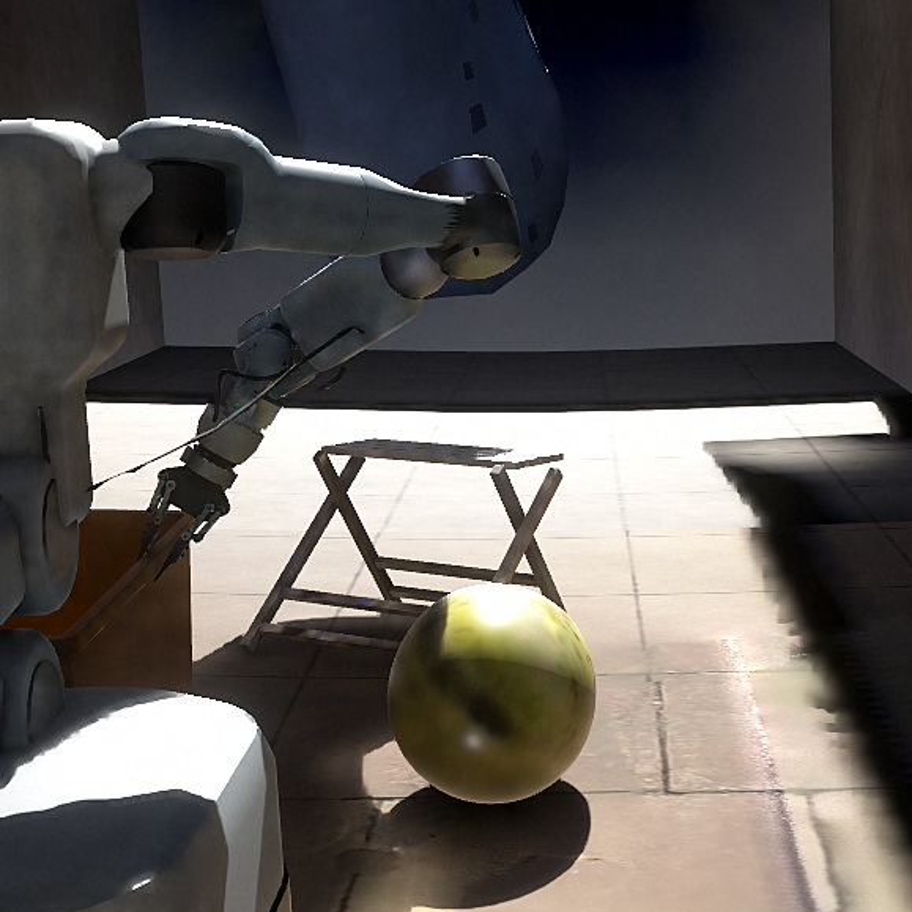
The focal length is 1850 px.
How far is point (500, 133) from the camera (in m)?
3.350
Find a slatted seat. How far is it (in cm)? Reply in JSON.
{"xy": [345, 478], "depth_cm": 298.9}
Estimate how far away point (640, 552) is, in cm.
351.9
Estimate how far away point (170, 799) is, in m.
1.457
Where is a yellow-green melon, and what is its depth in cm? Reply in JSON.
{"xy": [495, 741], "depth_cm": 202.3}
